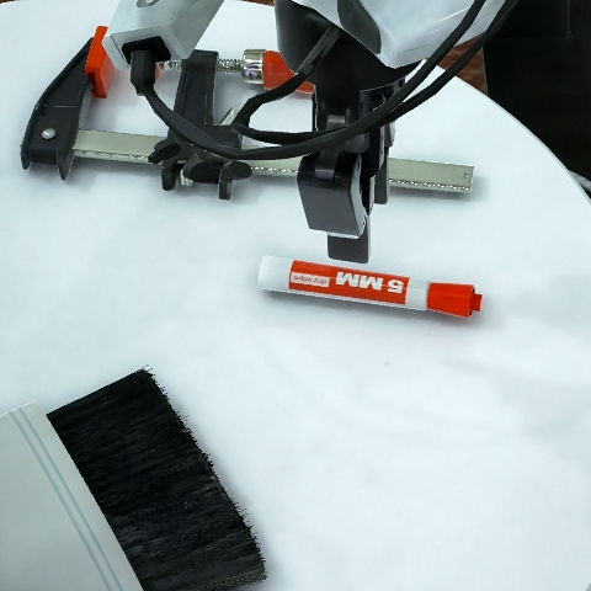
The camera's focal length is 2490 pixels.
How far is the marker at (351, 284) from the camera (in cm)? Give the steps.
Actual size: about 9.2 cm
Endpoints: (258, 271), (427, 295)
Size in pixels = sqrt((427 - 258)^2 + (295 - 271)^2) = 171 px
Distance = focal length * actual size / size in pixels = 2490 * 9.2 / 171 = 134.0 cm
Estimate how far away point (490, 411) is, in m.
1.290
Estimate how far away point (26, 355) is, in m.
1.323
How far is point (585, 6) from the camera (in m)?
2.633
